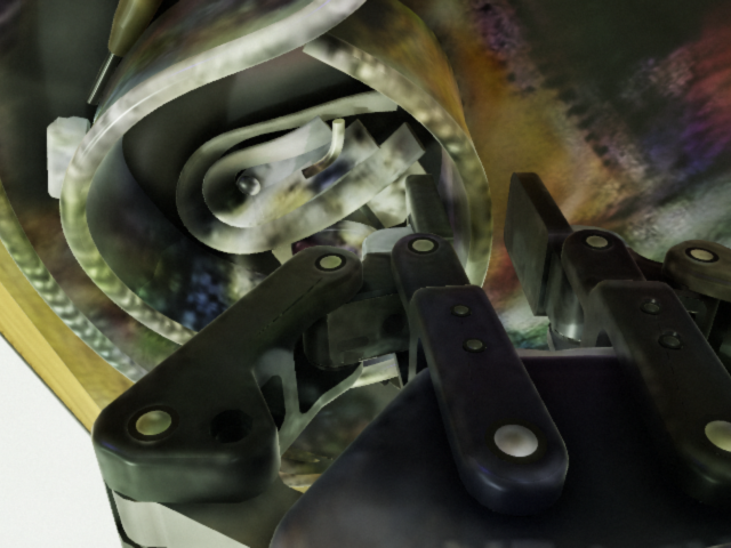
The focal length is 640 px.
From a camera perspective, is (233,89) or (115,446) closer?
(115,446)

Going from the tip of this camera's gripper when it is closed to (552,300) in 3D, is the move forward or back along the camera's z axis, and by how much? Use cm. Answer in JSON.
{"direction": "back", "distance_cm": 3.5}

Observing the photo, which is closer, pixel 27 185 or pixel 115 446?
pixel 115 446

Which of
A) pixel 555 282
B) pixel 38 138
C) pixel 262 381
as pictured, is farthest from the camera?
pixel 38 138

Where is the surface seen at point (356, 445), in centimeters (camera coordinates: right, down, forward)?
(-0.1, 2.3, 8.3)

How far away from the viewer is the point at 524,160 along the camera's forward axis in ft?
0.621

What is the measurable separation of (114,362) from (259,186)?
7.8cm

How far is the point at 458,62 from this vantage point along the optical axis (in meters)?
0.166

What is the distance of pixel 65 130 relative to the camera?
153 mm

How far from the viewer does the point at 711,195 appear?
194 millimetres

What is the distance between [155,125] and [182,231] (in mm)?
38

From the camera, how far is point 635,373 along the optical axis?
8.7 cm

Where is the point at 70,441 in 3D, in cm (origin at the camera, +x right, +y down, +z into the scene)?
(-81.3, 46.1, 176.6)

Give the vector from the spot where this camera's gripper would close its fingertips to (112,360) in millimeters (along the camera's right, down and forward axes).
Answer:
(-108, 45, 35)

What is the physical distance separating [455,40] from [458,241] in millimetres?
52

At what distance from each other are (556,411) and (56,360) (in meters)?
1.624

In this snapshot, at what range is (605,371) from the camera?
95 millimetres

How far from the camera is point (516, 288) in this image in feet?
0.742

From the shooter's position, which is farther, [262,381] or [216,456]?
[262,381]

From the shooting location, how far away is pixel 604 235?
12.7 cm

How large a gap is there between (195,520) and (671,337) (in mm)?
68

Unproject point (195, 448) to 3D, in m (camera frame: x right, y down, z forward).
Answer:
(-0.021, 0.022, 0.080)

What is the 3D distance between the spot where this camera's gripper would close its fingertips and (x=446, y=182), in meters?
0.020

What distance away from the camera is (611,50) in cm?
16.4

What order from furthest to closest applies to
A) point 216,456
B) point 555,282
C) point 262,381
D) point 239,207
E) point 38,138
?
point 239,207 → point 38,138 → point 555,282 → point 262,381 → point 216,456

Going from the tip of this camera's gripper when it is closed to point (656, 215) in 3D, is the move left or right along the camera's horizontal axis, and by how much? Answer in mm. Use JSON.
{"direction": "right", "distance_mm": 66}

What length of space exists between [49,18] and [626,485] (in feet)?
0.478
